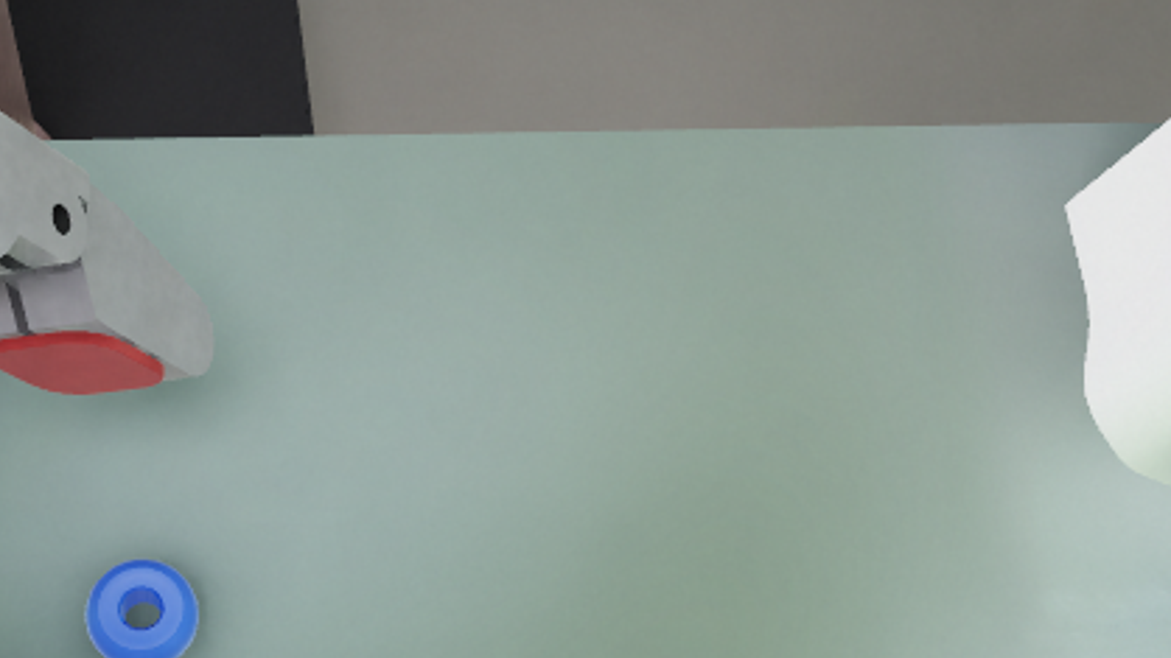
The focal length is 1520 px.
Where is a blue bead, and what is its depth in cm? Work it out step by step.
Pixel: (152, 578)
Endpoints: (102, 654), (181, 575)
Apparent size = √((181 - 102)² + (654 - 575)²) = 112 px
Actual size ≈ 2.8 cm
Depth = focal length × actual size / apparent size = 1520 × 2.8 / 112 = 38.0 cm
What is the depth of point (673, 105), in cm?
132.5
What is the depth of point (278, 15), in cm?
100.8
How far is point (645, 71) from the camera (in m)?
1.33
